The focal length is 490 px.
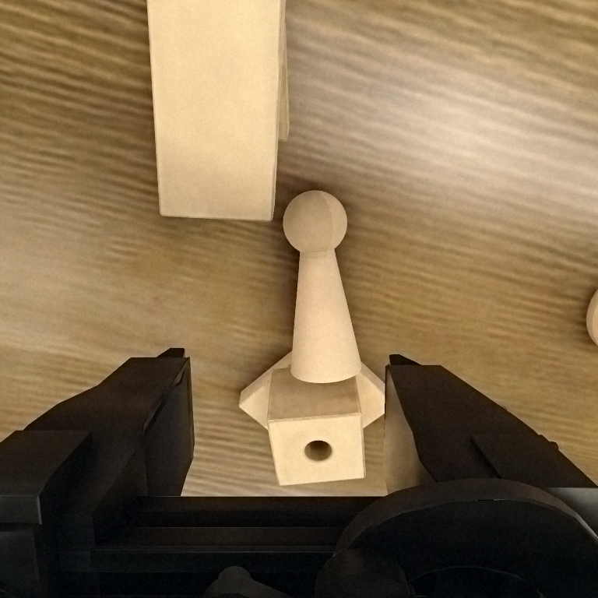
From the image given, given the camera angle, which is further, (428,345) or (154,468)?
(428,345)

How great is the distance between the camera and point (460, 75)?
14.7 centimetres

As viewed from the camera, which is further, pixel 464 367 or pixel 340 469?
pixel 464 367

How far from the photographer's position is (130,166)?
0.159m

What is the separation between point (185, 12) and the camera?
0.102 m

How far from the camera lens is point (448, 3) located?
13.9 cm

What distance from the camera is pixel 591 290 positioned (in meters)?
0.180

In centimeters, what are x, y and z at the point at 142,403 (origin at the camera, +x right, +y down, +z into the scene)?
(-2.4, 1.6, 7.6)

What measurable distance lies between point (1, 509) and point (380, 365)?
0.156 metres

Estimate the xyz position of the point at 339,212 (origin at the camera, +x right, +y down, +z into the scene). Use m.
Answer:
(0.012, -0.027, 0.150)

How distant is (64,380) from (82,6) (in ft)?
0.440

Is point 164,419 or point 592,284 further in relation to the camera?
point 592,284

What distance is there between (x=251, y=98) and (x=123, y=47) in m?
0.061

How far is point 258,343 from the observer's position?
19.0cm

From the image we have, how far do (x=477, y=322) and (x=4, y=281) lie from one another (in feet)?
0.577

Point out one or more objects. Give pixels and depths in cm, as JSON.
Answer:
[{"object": "rectangular wooden block", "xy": [213, 145], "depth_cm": 11.4}, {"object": "wooden cube", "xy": [300, 422], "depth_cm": 15.8}]

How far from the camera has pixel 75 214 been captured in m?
0.167

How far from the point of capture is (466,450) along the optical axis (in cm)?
6.4
